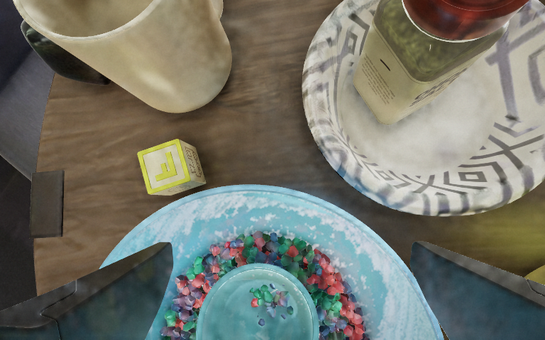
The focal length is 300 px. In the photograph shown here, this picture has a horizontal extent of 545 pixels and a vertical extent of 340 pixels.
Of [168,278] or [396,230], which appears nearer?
[168,278]

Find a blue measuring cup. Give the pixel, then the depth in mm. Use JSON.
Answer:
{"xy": [223, 304], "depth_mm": 177}

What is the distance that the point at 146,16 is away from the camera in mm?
122

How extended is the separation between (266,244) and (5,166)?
1.724m

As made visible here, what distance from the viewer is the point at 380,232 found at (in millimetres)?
200

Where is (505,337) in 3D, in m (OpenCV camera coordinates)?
(0.054, 0.039, 0.069)

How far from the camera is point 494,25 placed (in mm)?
105

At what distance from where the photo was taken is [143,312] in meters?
0.086

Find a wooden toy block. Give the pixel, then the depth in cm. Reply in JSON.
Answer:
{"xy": [181, 159], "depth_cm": 18.7}

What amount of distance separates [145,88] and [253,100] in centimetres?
7.7

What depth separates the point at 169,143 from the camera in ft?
0.622

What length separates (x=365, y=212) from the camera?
0.665 feet

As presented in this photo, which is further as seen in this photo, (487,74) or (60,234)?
(60,234)

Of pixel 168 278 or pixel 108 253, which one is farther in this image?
pixel 108 253

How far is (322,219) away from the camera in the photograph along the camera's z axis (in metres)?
0.151

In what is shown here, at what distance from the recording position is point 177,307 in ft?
0.608

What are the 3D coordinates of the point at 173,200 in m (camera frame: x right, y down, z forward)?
(-0.072, 0.022, 0.217)

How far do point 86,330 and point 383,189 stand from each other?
0.144 m

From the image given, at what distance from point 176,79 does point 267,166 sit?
8.3cm
